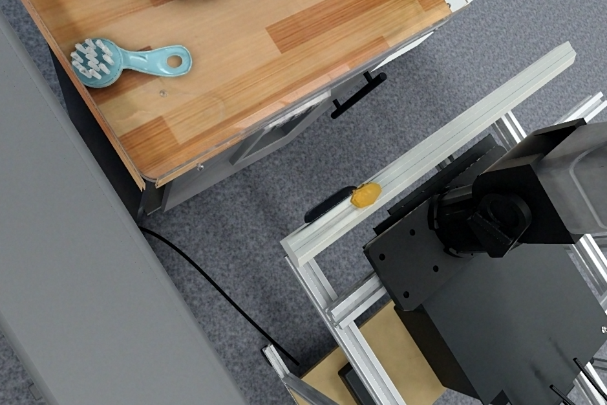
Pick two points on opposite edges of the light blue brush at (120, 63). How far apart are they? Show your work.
Real size ≈ 9.5 cm
Edge pixels: (71, 61), (191, 66)
Size in pixels = sqrt((191 - 71)^2 + (66 - 61)^2) = 120 px
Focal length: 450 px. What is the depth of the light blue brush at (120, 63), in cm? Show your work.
Distance = focal length * real size / size in pixels = 450 * 9.5 / 120 = 35.6 cm
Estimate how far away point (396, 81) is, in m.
1.208
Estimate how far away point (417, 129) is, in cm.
119.8
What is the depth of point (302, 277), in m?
0.420
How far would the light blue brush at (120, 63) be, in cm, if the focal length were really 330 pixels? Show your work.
Distance = focal length * real size / size in pixels = 330 * 9.5 / 120 = 26.1 cm
